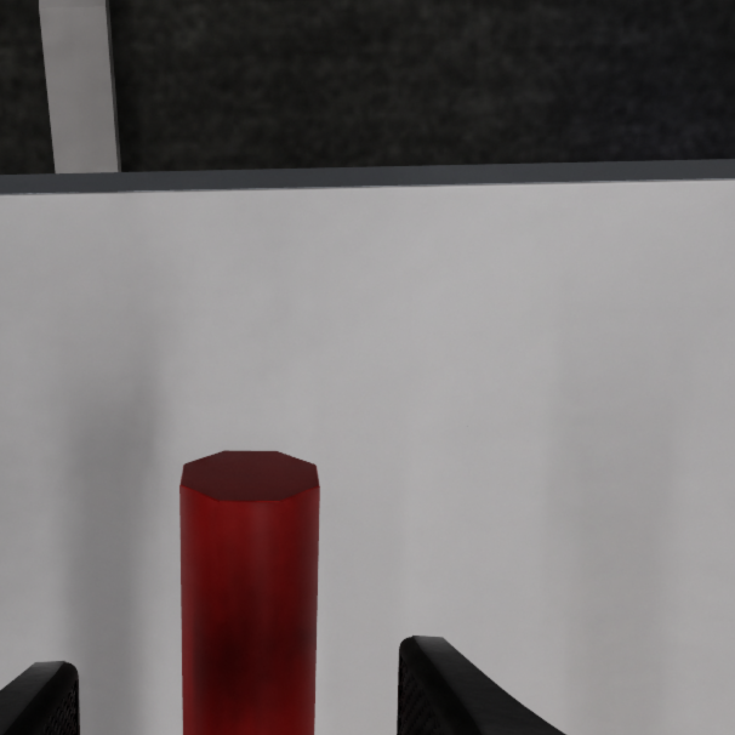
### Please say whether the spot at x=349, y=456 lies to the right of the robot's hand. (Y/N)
Y

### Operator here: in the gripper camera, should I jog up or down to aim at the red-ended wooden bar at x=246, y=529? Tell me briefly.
That's a move up.

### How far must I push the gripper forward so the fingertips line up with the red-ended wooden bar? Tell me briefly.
Close to 0.016 m.

